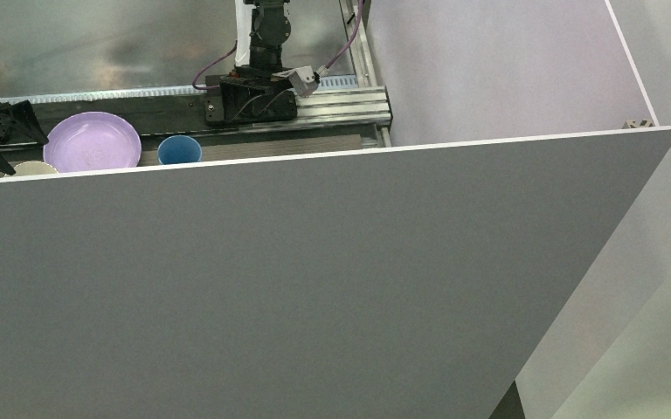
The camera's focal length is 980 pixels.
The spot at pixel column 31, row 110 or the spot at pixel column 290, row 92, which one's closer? The spot at pixel column 31, row 110.
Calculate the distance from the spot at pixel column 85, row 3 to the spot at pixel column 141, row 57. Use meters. 0.21 metres.
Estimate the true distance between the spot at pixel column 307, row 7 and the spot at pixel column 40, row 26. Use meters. 0.62 metres.
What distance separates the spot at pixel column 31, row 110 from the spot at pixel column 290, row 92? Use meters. 0.66 metres.
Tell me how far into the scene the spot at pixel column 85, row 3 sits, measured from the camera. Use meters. 2.28 metres.
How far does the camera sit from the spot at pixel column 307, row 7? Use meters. 2.35 metres.
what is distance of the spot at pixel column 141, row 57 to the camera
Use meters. 2.21 metres.
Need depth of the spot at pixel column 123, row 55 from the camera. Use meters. 2.21 metres.
